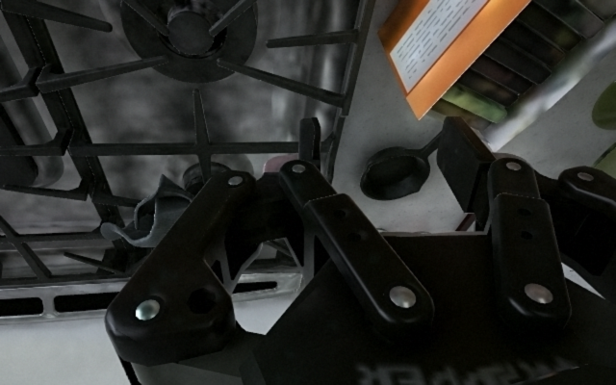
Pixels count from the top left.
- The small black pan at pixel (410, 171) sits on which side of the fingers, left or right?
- right
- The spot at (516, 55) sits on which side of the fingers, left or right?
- right
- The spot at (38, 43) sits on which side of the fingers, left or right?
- left
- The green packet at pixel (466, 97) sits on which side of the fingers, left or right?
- right
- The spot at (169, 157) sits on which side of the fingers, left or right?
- left
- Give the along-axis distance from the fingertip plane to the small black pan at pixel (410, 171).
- 325 millimetres
